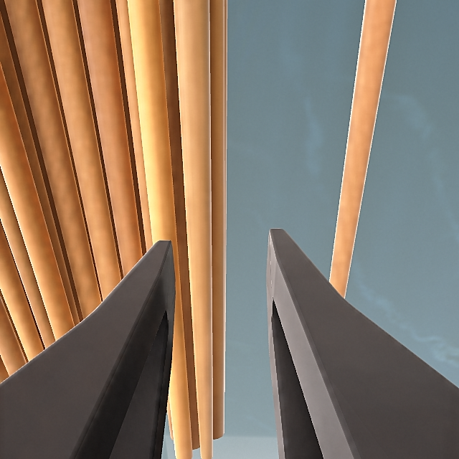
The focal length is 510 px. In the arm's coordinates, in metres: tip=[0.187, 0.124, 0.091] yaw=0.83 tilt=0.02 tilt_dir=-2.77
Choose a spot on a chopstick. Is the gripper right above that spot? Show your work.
Chopstick: at (367, 112)
Spot straight below the gripper: (224, 174)
Offset right in the picture ~ 0.038 m
Offset up in the picture ~ 0.012 m
Picture right, in the arm's axes = (cos(yaw), sin(yaw)) = (cos(0.83), sin(0.83)) = (0.675, 0.738)
Picture up, in the arm's axes = (-sin(yaw), cos(yaw)) = (-0.738, 0.675)
Move = offset right * picture right + offset up * picture up = 0.038 * (0.675, 0.738) + 0.012 * (-0.738, 0.675) = (0.017, 0.036) m
New position = tip + move = (0.187, 0.124) + (0.017, 0.036) = (0.204, 0.160) m
Distance to move = sqrt(0.017**2 + 0.036**2) = 0.040 m
Lined up (within 0.02 m)? 0.040 >= 0.02, so no
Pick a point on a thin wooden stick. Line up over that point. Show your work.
Thin wooden stick: at (70, 62)
Spot straight below the gripper: (224, 174)
Offset right in the picture ~ -0.034 m
Offset up in the picture ~ 0.031 m
Picture right, in the arm's axes = (cos(yaw), sin(yaw)) = (cos(0.83), sin(0.83)) = (0.675, 0.738)
Picture up, in the arm's axes = (-sin(yaw), cos(yaw)) = (-0.738, 0.675)
Move = offset right * picture right + offset up * picture up = -0.034 * (0.675, 0.738) + 0.031 * (-0.738, 0.675) = (-0.046, -0.004) m
New position = tip + move = (0.187, 0.124) + (-0.046, -0.004) = (0.141, 0.120) m
Distance to move = sqrt((-0.046)**2 + (-0.004)**2) = 0.046 m
Lined up to begin with (within 0.02 m)? 0.046 >= 0.02, so no
